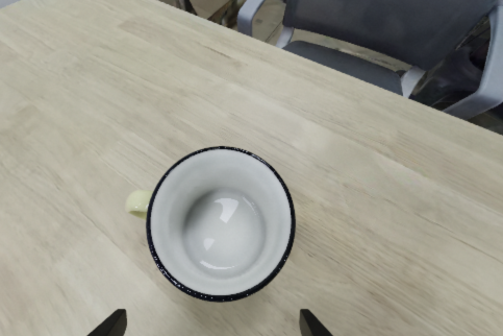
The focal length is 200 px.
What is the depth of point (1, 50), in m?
0.354
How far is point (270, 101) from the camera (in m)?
0.292
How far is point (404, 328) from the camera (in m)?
0.166
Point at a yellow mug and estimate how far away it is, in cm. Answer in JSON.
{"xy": [218, 217], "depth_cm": 20.0}
